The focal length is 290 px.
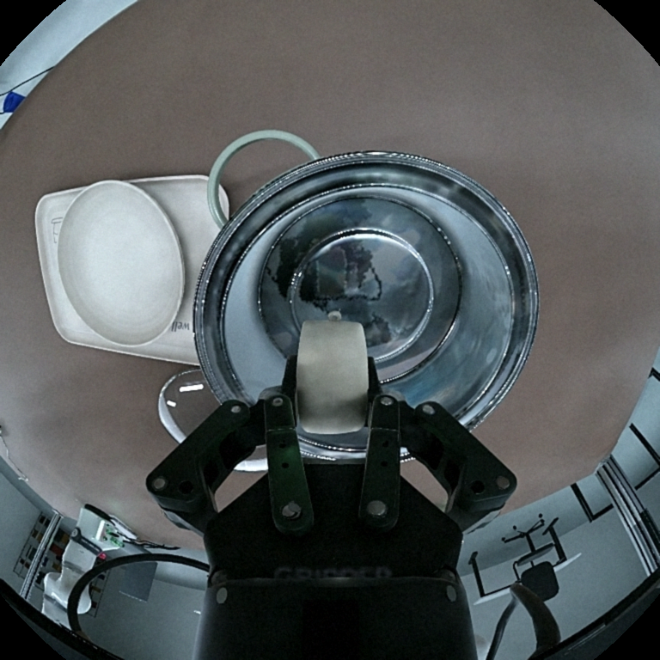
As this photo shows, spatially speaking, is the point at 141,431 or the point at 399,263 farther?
the point at 141,431

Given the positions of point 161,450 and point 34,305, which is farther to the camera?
point 161,450

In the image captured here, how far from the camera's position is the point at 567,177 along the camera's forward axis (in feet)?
0.77

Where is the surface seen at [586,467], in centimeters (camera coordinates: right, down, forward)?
(75.4, 40.3, 55.0)

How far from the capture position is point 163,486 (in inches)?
3.09

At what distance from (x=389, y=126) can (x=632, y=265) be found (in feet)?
1.47

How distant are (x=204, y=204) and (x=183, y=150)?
6.5 cm

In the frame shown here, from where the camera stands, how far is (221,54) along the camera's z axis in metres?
0.18

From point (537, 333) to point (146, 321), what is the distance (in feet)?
1.69

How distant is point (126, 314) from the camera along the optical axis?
0.30 meters

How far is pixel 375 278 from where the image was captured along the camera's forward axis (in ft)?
0.81

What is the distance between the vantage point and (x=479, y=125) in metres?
0.22

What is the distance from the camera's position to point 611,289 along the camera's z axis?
30.1 centimetres

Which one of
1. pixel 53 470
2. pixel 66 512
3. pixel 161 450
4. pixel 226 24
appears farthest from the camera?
pixel 66 512

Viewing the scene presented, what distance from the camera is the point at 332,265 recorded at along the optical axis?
0.24 metres

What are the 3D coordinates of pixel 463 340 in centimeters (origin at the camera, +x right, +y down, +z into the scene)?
(12.6, 1.0, 25.4)

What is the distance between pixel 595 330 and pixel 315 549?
514mm
